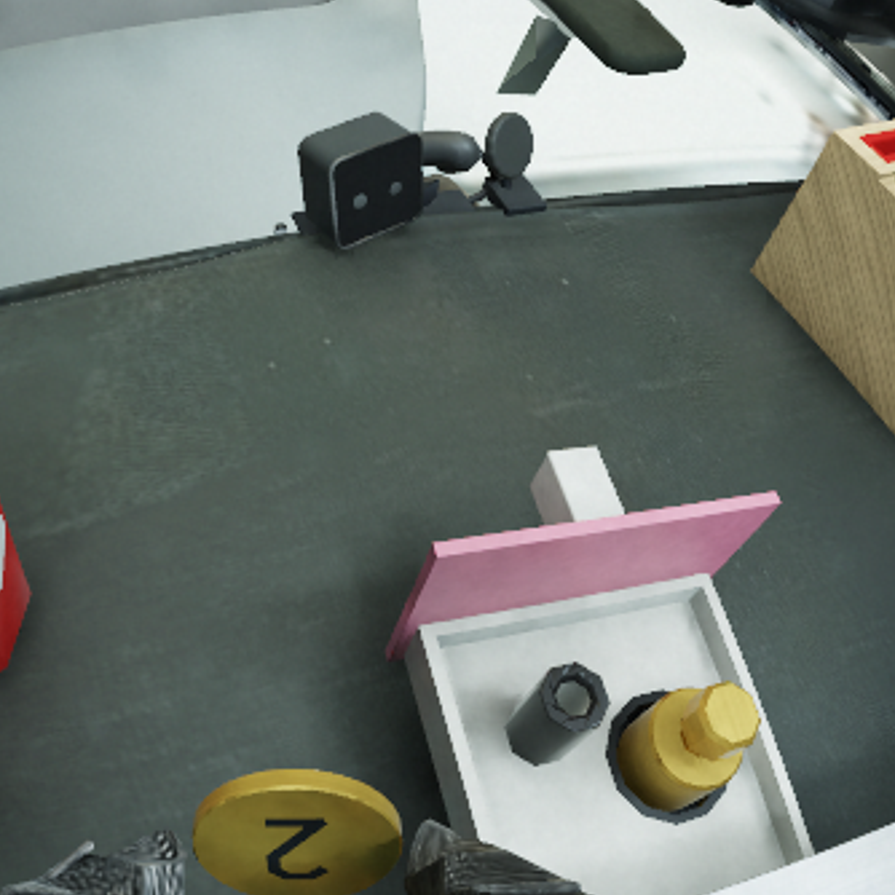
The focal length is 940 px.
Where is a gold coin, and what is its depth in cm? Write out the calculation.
Location: (277, 840)
Opposite edges: (193, 836), (401, 836)
Span in pixels = 401 − 193 = 208 px
Real span ≈ 2.7 cm
Depth = focal length × real span ÷ span in pixels = 940 × 2.7 ÷ 208 = 12.2 cm
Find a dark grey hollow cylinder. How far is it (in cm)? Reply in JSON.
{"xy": [569, 698], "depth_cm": 23.8}
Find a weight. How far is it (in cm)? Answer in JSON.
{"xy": [671, 743], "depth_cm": 23.5}
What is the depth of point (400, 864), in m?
0.264
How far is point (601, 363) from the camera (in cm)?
37.7
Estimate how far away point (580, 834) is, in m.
0.238
